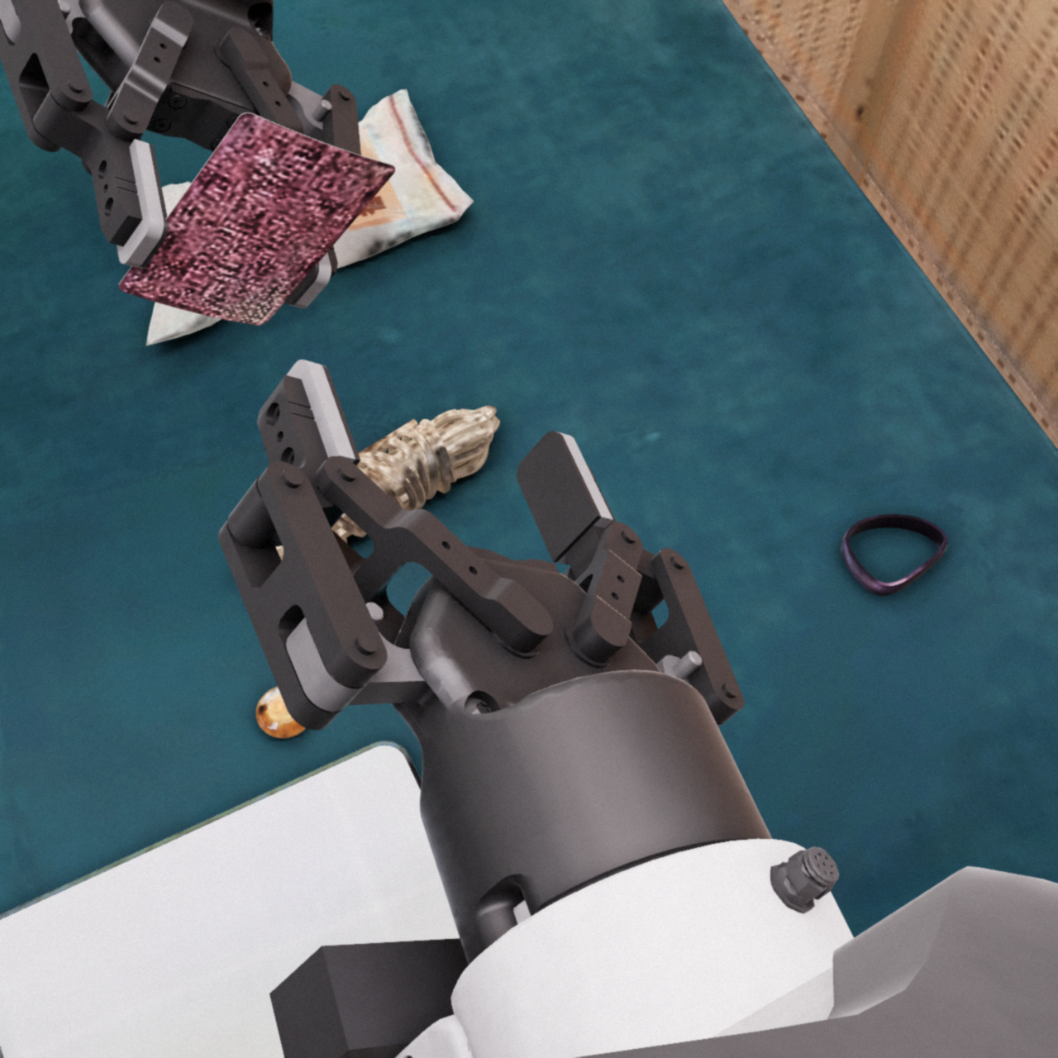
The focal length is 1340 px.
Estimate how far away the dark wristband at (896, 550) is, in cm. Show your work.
True size ≈ 4.5 cm
Opposite edges: (868, 517), (918, 577)
Apparent size = √((918 − 868)² + (577 − 517)²) = 78 px
Distance = focal length × true size / apparent size = 1340 × 4.5 / 78 = 77.3 cm
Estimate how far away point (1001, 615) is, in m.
0.757
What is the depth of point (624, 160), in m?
0.935
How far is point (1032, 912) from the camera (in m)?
0.148
